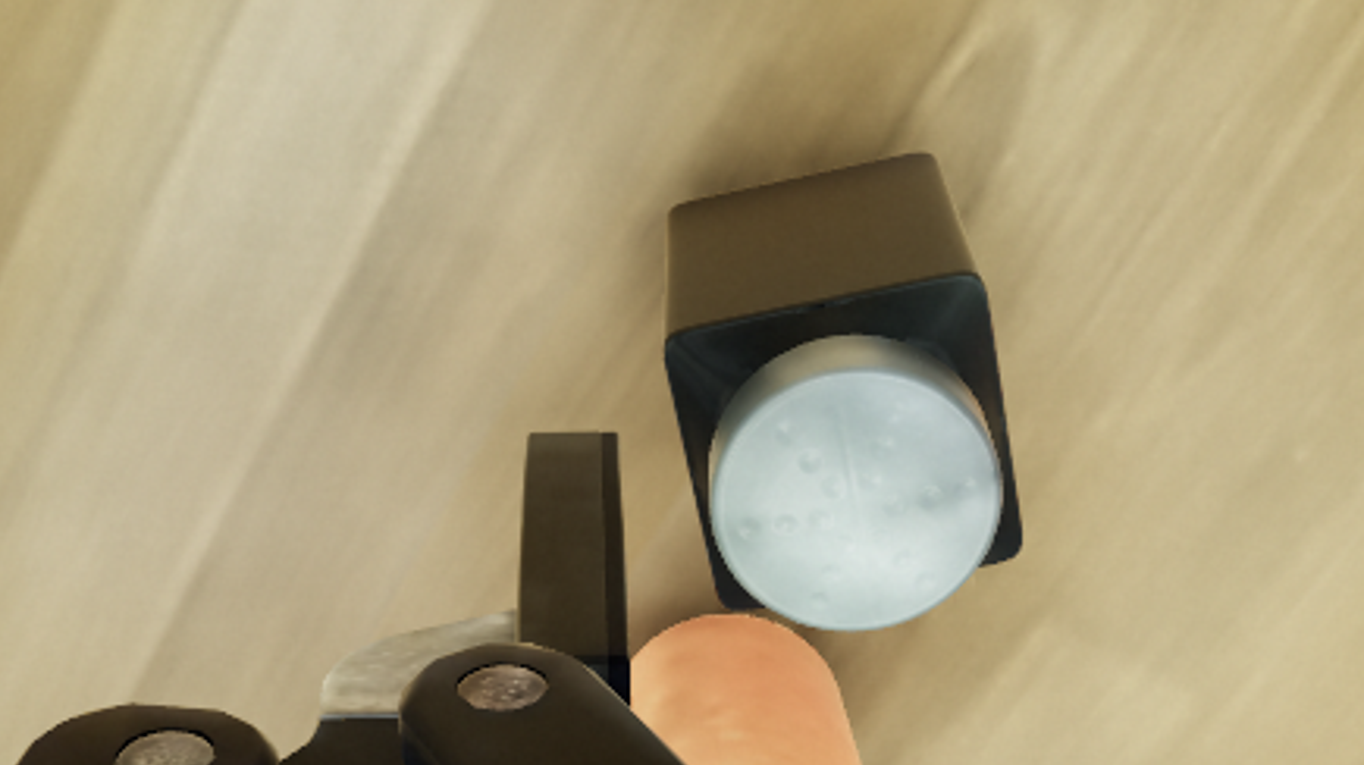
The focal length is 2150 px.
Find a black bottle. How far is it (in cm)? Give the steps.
Position in the image: (854, 274)
Edges: (680, 436), (999, 367)
Apparent span = sqrt((999 - 680)**2 + (436 - 367)**2) = 326 px
Actual span ~ 3.5 cm
Depth = focal length * actual span / apparent span = 2150 * 3.5 / 326 = 23.1 cm
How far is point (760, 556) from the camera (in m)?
0.229
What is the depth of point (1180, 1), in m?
0.263
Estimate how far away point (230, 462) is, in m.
0.298
